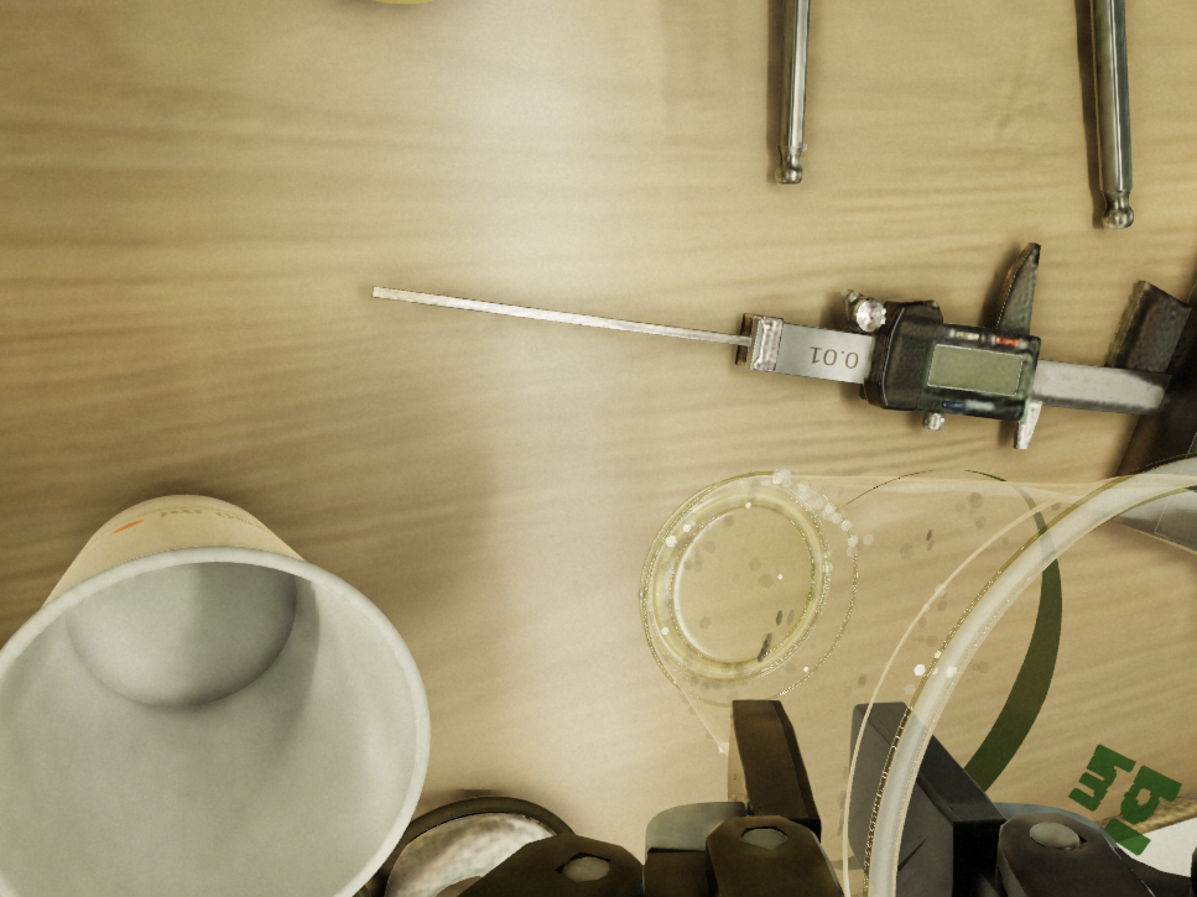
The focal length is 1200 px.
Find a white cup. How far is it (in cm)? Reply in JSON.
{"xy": [105, 812], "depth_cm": 27.8}
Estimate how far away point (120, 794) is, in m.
0.29
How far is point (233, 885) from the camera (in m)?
0.27
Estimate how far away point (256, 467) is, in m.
0.34
